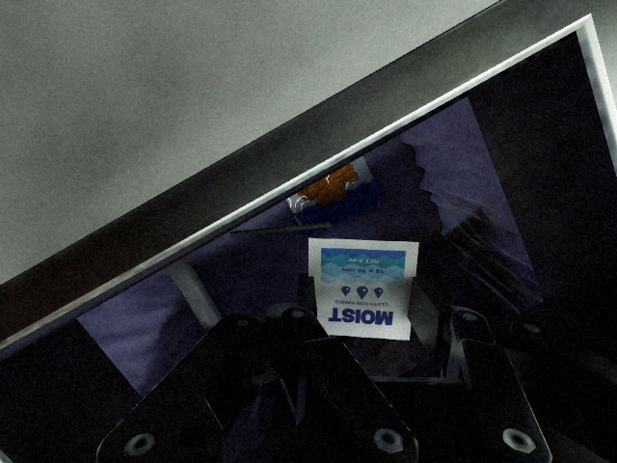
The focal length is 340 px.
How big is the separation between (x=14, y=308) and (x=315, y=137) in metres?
0.12

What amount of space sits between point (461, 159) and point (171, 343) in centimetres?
37.6

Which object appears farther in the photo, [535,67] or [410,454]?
[535,67]

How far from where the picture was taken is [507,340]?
0.12 m

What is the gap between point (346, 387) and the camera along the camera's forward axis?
0.08 meters

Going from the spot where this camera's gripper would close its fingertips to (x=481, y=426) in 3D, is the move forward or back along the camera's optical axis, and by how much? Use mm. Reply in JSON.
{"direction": "back", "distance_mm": 97}

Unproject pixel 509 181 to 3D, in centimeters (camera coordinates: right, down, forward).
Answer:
(11.0, -2.7, 18.7)

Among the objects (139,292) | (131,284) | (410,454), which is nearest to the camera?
(410,454)

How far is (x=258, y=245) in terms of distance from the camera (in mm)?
490

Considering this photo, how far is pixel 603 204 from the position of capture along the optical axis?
0.442ft

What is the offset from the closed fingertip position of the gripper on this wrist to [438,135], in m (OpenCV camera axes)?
(0.121, -0.137, 0.214)

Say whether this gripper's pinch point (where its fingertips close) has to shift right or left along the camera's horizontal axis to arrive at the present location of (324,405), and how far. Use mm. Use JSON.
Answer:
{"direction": "left", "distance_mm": 21}

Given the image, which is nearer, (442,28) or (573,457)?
(573,457)

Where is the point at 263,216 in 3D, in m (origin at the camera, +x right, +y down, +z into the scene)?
(-0.063, -0.021, 0.481)

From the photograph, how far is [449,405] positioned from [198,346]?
0.07 metres

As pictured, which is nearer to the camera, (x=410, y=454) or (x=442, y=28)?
(x=410, y=454)

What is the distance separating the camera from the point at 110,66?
10.1 centimetres

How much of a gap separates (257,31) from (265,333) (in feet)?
0.31

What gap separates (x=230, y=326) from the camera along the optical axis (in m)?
0.11

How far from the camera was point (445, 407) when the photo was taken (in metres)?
0.08

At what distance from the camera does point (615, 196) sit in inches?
5.02

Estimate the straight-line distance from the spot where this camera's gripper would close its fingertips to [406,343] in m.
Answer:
0.42

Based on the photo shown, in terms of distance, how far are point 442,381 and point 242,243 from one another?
1.355ft

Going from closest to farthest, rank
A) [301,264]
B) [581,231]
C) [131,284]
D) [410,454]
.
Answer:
[410,454], [131,284], [581,231], [301,264]

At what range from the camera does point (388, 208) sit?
500 mm

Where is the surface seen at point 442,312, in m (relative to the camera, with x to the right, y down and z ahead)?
(0.050, 0.030, 0.129)
